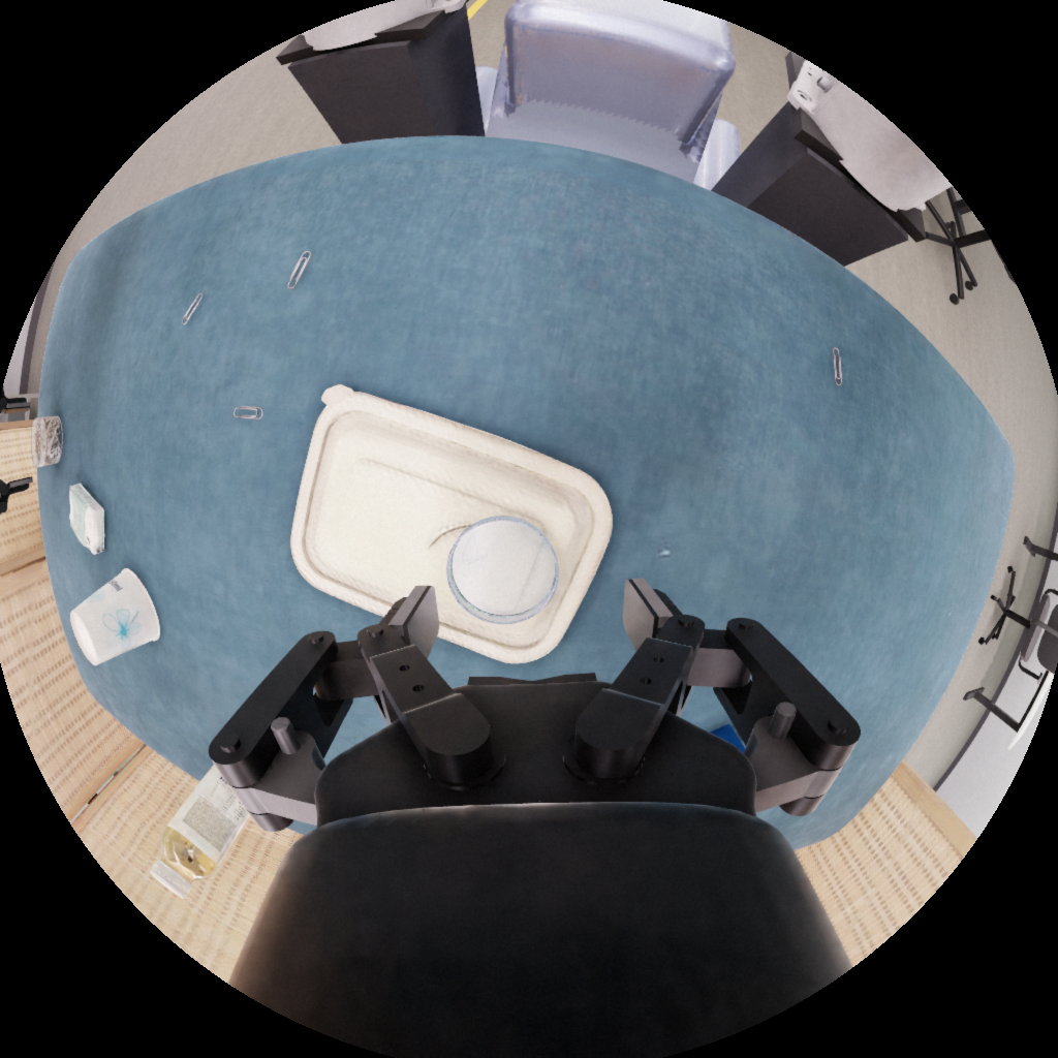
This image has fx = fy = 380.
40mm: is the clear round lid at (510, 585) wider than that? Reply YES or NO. YES
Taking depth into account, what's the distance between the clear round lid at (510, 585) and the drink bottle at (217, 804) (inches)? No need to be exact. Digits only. 15
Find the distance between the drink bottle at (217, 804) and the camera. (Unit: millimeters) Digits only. 202
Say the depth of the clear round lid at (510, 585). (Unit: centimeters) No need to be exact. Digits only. 21
